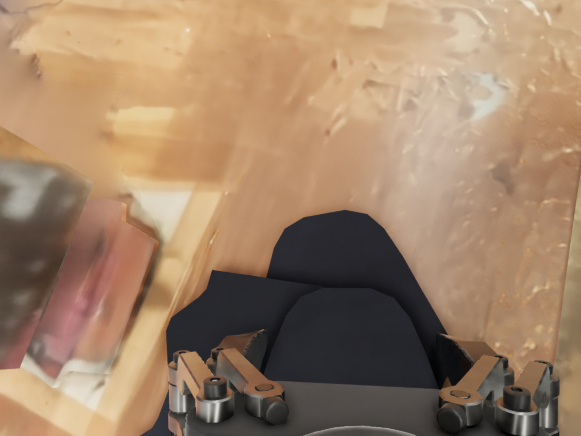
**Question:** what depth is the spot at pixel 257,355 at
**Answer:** 204 mm

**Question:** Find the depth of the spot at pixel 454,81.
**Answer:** 273 mm

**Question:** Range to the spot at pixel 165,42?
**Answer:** 319 mm

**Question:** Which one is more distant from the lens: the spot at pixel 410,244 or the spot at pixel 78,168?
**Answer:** The spot at pixel 78,168

